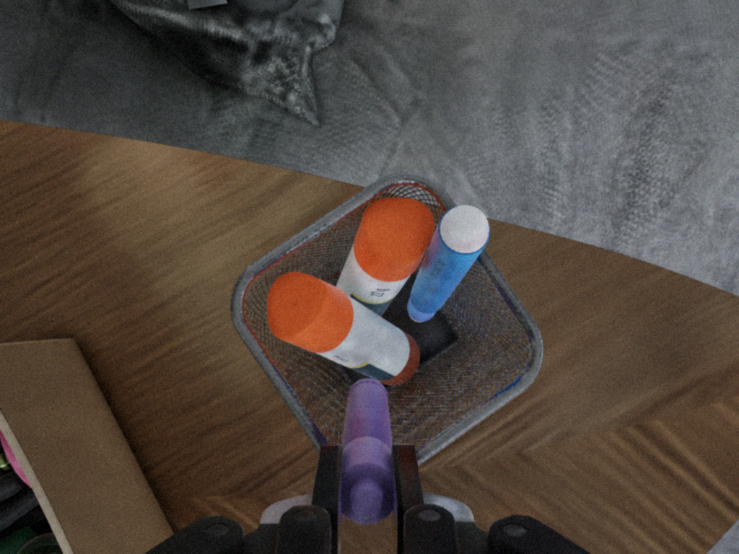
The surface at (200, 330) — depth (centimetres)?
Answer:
approx. 36.5cm
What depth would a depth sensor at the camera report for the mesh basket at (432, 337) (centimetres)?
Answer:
approx. 36.5cm
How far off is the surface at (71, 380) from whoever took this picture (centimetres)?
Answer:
approx. 33.1cm
